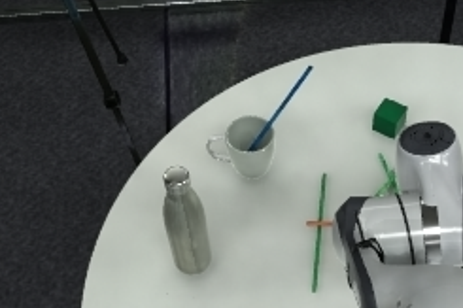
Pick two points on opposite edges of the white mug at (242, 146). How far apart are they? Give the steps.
Real span ~ 10.3 cm
Edges: (232, 163), (262, 117)
Span in the image = sqrt((262 - 232)**2 + (163 - 117)**2) = 55 px
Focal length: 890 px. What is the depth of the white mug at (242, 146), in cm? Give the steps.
Distance from the camera = focal length * real span / span in the image = 890 * 10.3 / 55 = 166.7 cm
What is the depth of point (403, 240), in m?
1.071
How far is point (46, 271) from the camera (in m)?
2.430
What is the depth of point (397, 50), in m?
1.861
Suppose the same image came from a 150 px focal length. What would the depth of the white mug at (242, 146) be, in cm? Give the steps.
Distance from the camera = focal length * real span / span in the image = 150 * 10.3 / 55 = 28.1 cm
